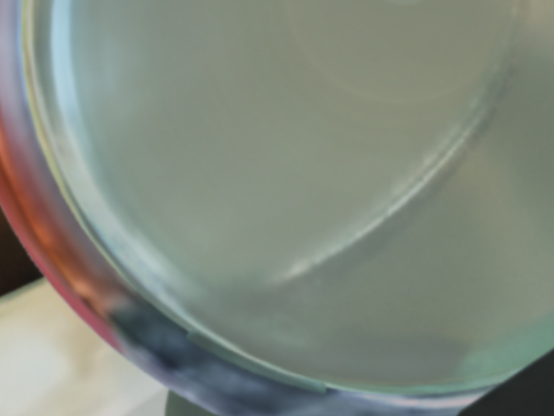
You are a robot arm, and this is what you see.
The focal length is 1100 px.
The camera sees the spot at [78, 201] at a depth of 16.3 cm.
The estimated depth of the spot at [500, 189] from the camera is 18.2 cm.
Relative to the camera, the spot at [486, 111] sits at a depth of 19.2 cm.
Relative to the camera, the spot at [251, 395] sits at a depth of 17.1 cm.
In this image, the depth of the spot at [434, 312] is roughly 17.4 cm.
Measured from the camera, the spot at [147, 352] is 16.9 cm away.
